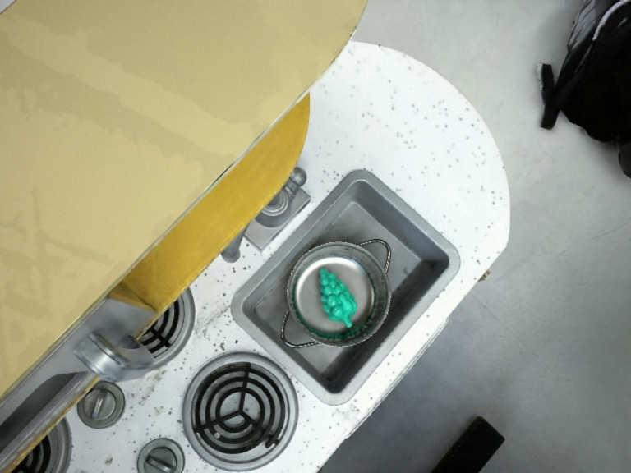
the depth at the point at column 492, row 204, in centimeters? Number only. 79.6
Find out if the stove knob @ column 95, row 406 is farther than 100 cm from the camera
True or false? False
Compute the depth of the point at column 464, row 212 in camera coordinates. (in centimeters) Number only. 79.1
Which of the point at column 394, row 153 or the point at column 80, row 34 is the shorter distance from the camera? point at column 80, row 34
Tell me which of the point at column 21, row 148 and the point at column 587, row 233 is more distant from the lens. point at column 587, row 233
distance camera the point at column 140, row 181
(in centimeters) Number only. 33.6
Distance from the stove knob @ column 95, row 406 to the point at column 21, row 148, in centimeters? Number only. 43.9
